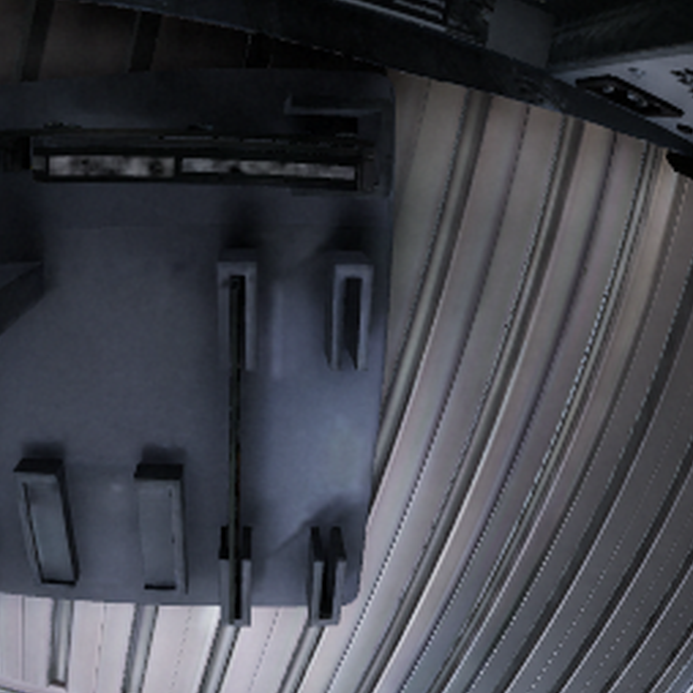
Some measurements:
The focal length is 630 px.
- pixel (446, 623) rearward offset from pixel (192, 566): 3.9 centimeters
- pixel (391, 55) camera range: 18.4 centimeters
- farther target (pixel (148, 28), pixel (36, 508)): pixel (36, 508)
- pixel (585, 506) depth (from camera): 27.5 centimeters
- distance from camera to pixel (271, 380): 22.6 centimeters
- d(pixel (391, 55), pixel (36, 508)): 21.2 centimeters
